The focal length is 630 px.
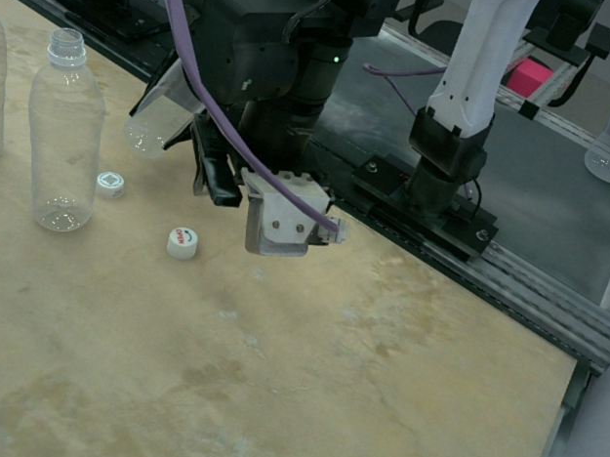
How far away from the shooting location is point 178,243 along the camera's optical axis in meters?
0.66

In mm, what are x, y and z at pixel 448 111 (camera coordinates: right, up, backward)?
(161, 131, -702)

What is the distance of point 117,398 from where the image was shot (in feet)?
1.74

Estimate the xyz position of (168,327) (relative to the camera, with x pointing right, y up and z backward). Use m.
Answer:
(-0.131, -0.095, -0.600)

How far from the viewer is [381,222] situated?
83.4 centimetres

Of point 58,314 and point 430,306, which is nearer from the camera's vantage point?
point 58,314

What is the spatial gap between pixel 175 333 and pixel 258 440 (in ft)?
0.43

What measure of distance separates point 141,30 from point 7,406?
0.65 metres

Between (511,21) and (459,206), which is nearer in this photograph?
(511,21)

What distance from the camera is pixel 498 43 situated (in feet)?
2.05

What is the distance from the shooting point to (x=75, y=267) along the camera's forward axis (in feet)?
2.04

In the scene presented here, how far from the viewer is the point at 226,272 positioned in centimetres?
67.5

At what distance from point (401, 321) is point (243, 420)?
8.91 inches

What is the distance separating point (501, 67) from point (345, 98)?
40.3 cm

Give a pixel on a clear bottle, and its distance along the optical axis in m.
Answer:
(54,91), 0.541 m

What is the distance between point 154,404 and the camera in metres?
0.54

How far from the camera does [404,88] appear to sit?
1132 millimetres
